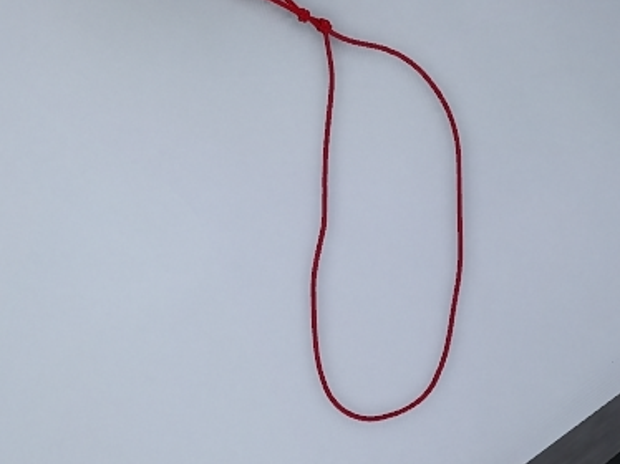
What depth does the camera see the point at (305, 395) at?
Approx. 71.1 cm
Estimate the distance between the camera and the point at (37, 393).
Approx. 66.0 cm
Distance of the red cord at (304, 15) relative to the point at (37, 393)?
Approx. 24.8 cm
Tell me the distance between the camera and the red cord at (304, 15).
Approx. 71.1 cm
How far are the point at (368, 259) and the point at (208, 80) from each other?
Approx. 13.5 cm
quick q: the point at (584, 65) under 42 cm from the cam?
No
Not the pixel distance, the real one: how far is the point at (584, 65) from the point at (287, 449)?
Approx. 29.7 cm
